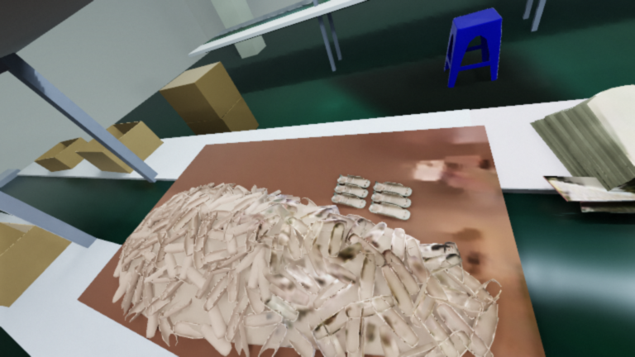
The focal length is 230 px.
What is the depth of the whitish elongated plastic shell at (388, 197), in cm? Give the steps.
Actual size: about 9.3 cm
Edge pixels: (372, 195), (410, 202)
Size in pixels = sqrt((410 - 372)^2 + (202 - 195)^2) = 39 px
Depth = focal length * actual size / size in pixels = 230 * 9.3 / 39 = 54.8 cm
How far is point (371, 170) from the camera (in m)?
0.651
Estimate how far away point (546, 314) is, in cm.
35.9
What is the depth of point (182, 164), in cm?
106.7
